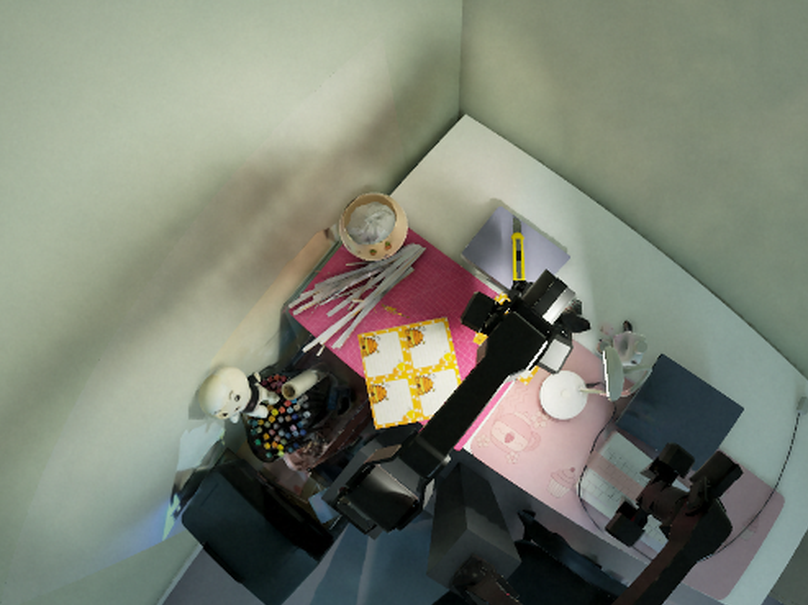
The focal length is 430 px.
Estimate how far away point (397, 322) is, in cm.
84.9
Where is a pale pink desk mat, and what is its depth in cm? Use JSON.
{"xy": [540, 466], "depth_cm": 78.3}
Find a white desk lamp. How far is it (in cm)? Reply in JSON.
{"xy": [558, 391], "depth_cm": 80.0}
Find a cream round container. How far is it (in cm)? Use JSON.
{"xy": [387, 243], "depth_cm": 80.2}
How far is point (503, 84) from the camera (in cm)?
81.1
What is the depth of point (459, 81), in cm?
89.6
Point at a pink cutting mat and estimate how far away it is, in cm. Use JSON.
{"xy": [444, 294], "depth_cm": 86.7}
